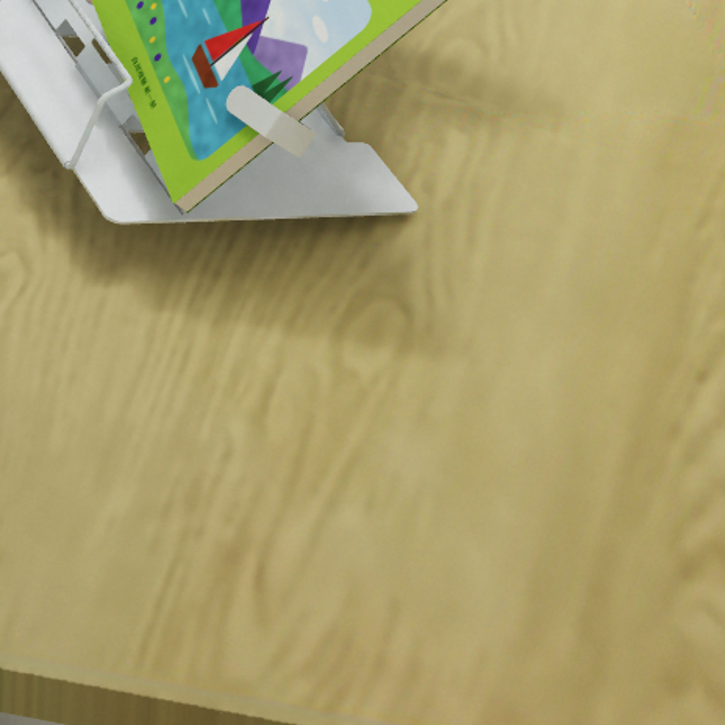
Seen from the camera, the spot at (133, 216) lies at a depth of 1.24 m.
The spot at (160, 102) appears at a camera distance of 1.25 m.
The camera's distance to the spot at (119, 197) comes out to 1.25 m.
From the spot at (303, 182) to the spot at (119, 197) it is 0.10 m.
The spot at (227, 174) is at a depth of 1.21 m.
In this image, the depth of the spot at (171, 208) is roughly 1.25 m.
The estimated depth of the spot at (239, 146) from the camera is 1.21 m.
